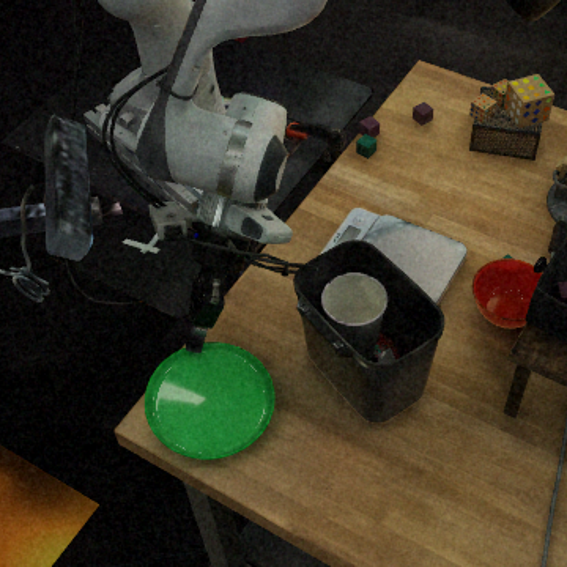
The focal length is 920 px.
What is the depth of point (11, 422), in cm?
209.1
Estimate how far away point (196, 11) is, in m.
1.02
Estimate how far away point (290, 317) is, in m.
1.35
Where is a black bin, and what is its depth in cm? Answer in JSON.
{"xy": [400, 378], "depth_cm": 114.7}
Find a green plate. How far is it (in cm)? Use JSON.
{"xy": [207, 424], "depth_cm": 122.7}
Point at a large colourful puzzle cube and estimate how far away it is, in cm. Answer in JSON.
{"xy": [537, 104], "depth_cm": 146.6}
